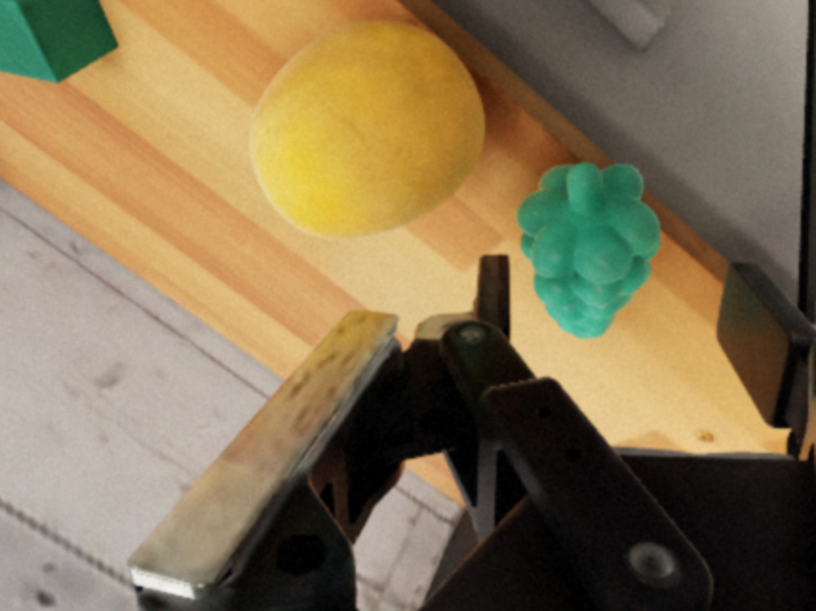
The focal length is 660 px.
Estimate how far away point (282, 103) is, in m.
0.17
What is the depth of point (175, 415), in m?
0.34
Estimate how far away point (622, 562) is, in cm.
7.0
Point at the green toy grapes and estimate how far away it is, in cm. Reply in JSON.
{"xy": [575, 242], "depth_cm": 17.9}
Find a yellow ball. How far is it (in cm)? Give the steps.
Pixel: (326, 118)
Edge pixels: (260, 182), (471, 76)
Size in pixels = √((471 − 260)² + (182 − 76)²) = 236 px
Actual size ≈ 6.1 cm
Depth = focal length × actual size ÷ size in pixels = 660 × 6.1 ÷ 236 = 17.1 cm
